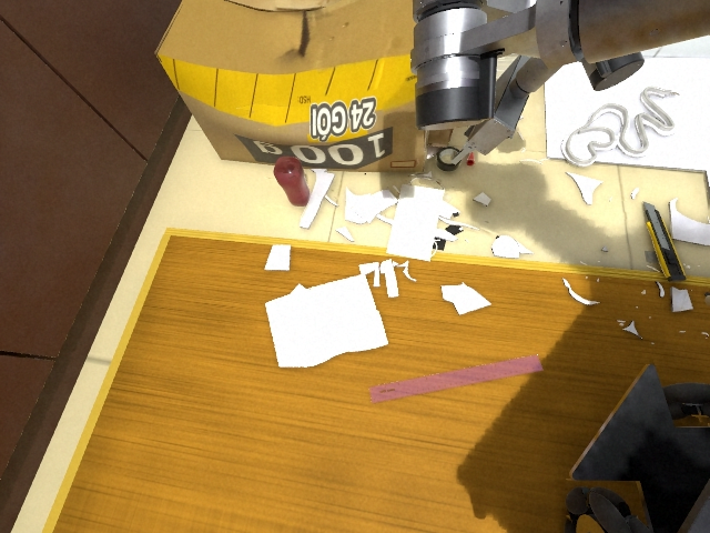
Input: need distance the pink plastic ruler at (494, 372) to the white wavy strip at (574, 146)
A rough figure will do.
Output: 54 cm.
Input: need distance the spot at pixel (374, 424) to the spot at pixel (323, 323)
A rough figure will do.
Output: 20 cm.
Input: need distance the spot at pixel (662, 199) to the spot at pixel (622, 422)
A rough figure will do.
Output: 52 cm.
